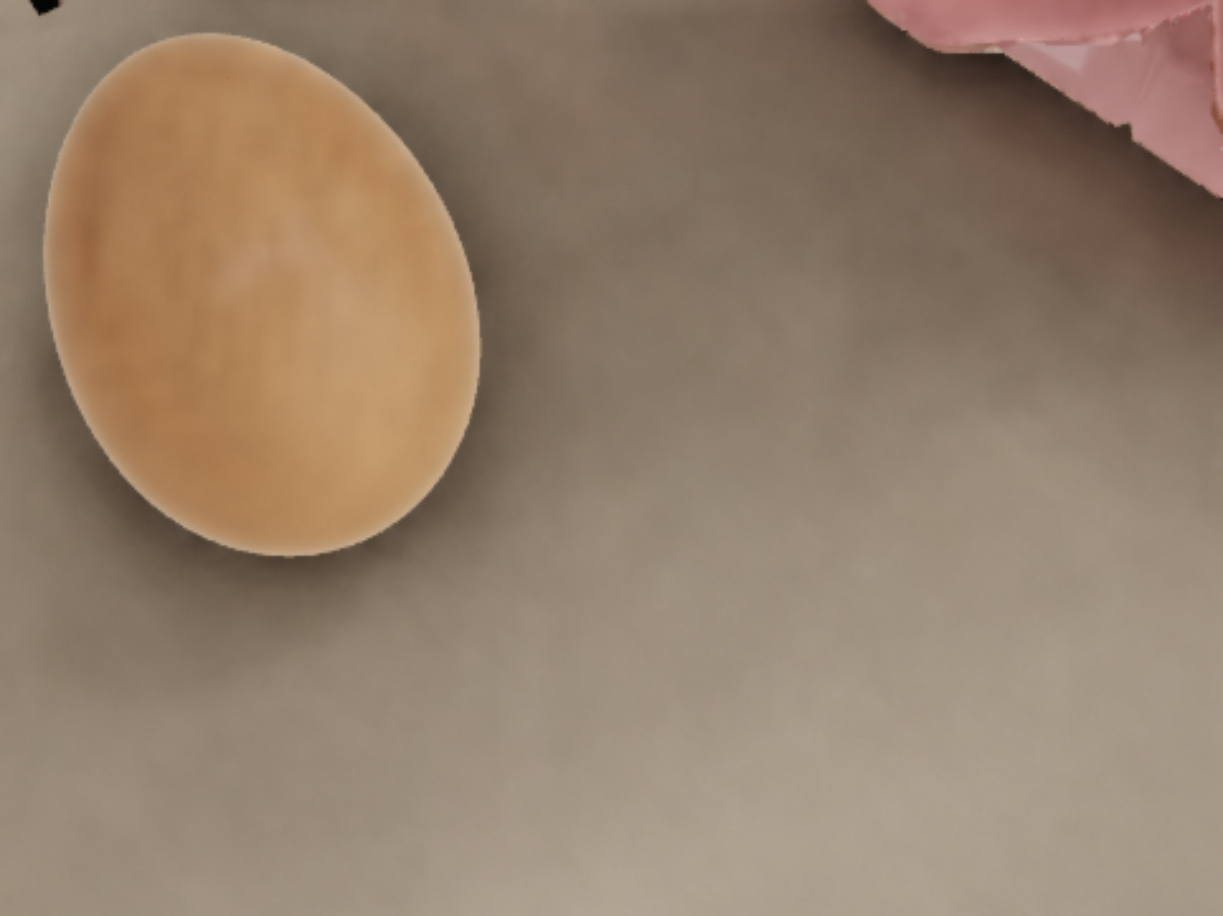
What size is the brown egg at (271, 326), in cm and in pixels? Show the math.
True size ≈ 5.1 cm
Edge pixels: (135, 53), (375, 534)
Size in the image = √((375 - 135)² + (534 - 53)²) = 538 px
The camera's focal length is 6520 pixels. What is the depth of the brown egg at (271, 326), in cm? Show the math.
Distance from the camera = focal length · true size / size in the image = 6520 · 5.1 / 538 = 61.8 cm
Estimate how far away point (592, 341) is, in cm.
63.8
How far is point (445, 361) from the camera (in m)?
0.61
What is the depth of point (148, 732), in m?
0.63
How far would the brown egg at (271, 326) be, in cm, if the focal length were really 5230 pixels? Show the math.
Distance from the camera = focal length · true size / size in the image = 5230 · 5.1 / 538 = 49.6 cm
